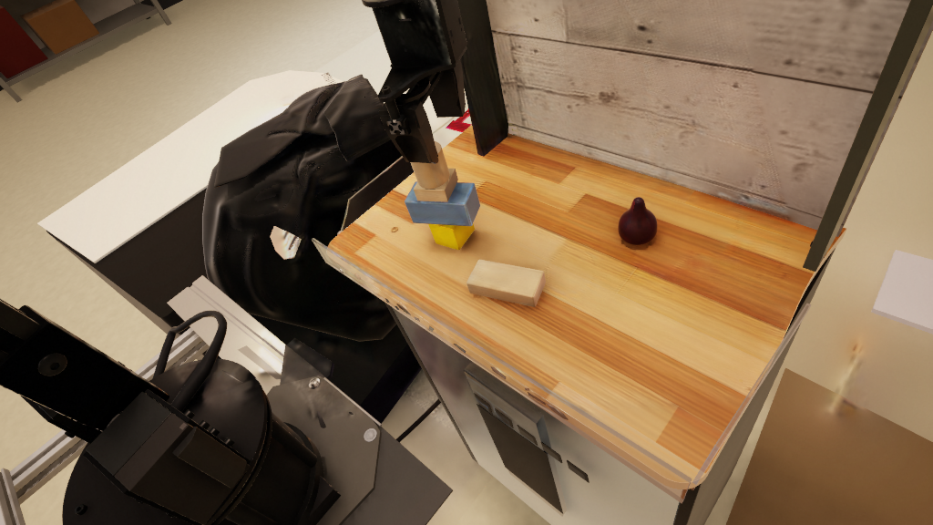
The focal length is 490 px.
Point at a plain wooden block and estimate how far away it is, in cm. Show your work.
Position in the image: (514, 288)
Edges: (470, 275), (542, 289)
Span in pixels = √((542 - 470)² + (289 - 275)²) = 73 px
True span ≈ 6.4 cm
Depth = focal length × true span / span in pixels = 490 × 6.4 / 73 = 43.0 cm
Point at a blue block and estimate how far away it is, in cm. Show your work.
Position in the image: (459, 211)
Edges: (404, 203), (480, 204)
Span in pixels = √((480 - 404)² + (204 - 203)²) = 76 px
True span ≈ 6.9 cm
Depth = focal length × true span / span in pixels = 490 × 6.9 / 76 = 44.5 cm
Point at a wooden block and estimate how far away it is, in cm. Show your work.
Position in the image: (420, 195)
Edges: (417, 198), (457, 181)
Span in pixels = √((457 - 417)² + (198 - 181)²) = 43 px
True span ≈ 3.9 cm
Depth = focal length × true span / span in pixels = 490 × 3.9 / 43 = 44.4 cm
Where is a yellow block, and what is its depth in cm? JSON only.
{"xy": [457, 241], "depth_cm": 46.4}
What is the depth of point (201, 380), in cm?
26.9
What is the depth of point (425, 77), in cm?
31.5
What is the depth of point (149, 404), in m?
0.21
